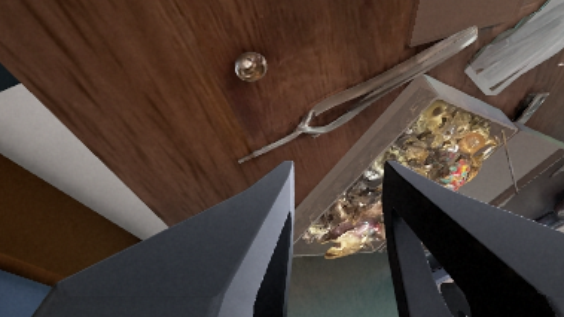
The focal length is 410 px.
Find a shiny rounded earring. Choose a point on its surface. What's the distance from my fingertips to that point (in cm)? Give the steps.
Where the fingertips would meet: pixel (338, 180), depth ≈ 11.8 cm
Shiny rounded earring: pixel (246, 70), depth ≈ 14.6 cm
Ahead = object depth − fingertip depth = 14.6 − 11.8 = 2.8 cm
Right of the fingertips ≈ -3.1 cm
Down from the fingertips ≈ -3.6 cm
Straight-line distance = √(ahead² + right² + down²) = √(2.8² + (-3.1)² + (-3.6)²) = 5.5 cm
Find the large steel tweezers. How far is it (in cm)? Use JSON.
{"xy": [415, 63], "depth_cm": 18.3}
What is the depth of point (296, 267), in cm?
32.7
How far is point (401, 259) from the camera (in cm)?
9.8
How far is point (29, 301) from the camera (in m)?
0.972
